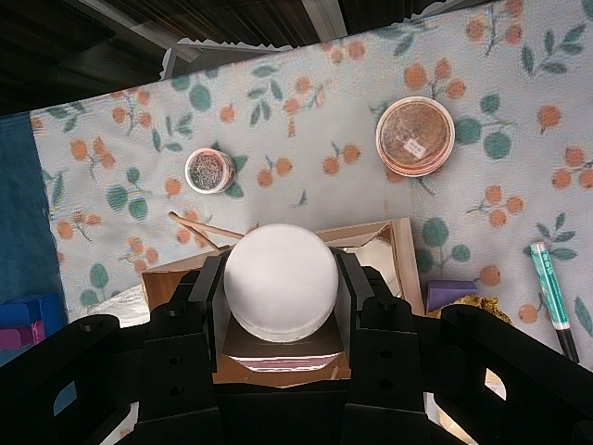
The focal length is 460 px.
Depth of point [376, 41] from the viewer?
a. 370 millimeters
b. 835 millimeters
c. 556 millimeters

c

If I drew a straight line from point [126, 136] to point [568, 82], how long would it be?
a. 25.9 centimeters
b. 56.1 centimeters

b

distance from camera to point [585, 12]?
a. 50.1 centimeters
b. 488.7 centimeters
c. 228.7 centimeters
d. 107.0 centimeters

a

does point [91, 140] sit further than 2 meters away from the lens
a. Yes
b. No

b

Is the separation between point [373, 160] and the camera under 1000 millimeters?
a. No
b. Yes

b

